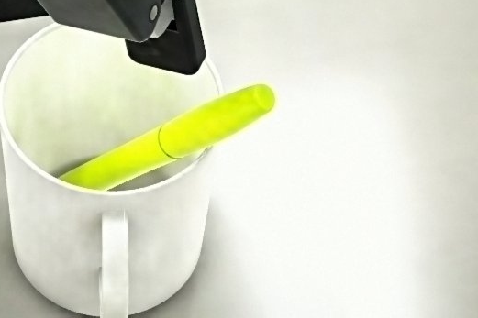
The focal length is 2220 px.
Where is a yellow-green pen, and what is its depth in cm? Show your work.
Location: (116, 160)
Edges: (111, 150), (126, 181)
Size in pixels = √((126 − 111)² + (181 − 150)²) = 34 px
Actual size ≈ 1.1 cm
Distance = focal length × actual size ÷ size in pixels = 2220 × 1.1 ÷ 34 = 71.8 cm
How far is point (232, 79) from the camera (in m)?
0.81
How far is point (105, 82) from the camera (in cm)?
75.1
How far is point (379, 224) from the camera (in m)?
0.77
